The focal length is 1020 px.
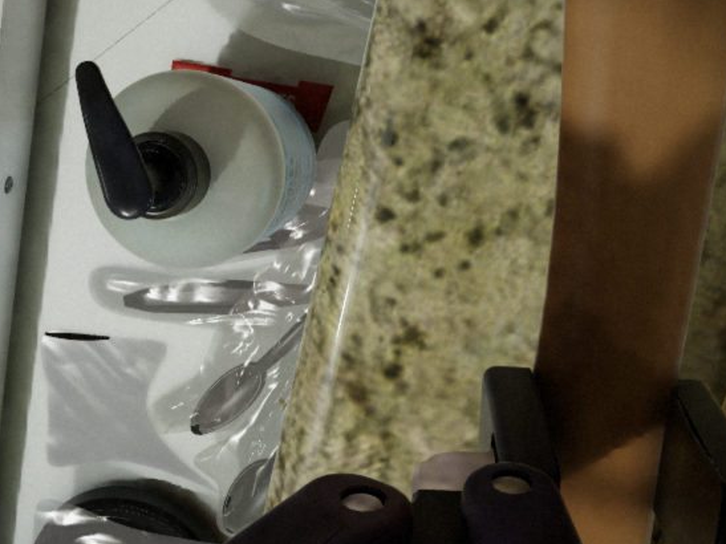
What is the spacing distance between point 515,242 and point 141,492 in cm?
26.0

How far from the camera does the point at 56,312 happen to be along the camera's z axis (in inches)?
18.91

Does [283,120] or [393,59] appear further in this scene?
[283,120]

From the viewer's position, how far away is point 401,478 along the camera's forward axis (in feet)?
1.19

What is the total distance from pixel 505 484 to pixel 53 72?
37.3 centimetres

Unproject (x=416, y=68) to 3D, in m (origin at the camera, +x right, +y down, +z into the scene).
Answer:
(0.017, -0.064, 0.318)

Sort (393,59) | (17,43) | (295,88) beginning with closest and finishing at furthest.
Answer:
(393,59) < (17,43) < (295,88)

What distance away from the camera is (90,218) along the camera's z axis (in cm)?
46.5

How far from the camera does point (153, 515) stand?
0.49 metres

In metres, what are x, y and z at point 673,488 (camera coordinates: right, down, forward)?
(0.047, 0.033, 0.156)

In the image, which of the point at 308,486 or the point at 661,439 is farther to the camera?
the point at 661,439

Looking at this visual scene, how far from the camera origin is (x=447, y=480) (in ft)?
0.45

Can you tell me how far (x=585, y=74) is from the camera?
0.15 m

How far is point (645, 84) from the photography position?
0.14 m

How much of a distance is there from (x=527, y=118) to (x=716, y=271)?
8.1 centimetres

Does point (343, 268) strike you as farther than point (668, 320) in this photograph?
Yes

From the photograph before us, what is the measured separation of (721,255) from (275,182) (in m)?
0.15

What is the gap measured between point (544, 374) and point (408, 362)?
188mm

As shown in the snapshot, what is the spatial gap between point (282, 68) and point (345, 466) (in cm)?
17.9

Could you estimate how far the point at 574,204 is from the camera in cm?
15.2

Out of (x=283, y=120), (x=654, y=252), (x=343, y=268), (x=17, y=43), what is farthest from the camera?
(x=17, y=43)

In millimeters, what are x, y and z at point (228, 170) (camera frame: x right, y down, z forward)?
(-43, -32, 323)

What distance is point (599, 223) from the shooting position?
5.99 inches
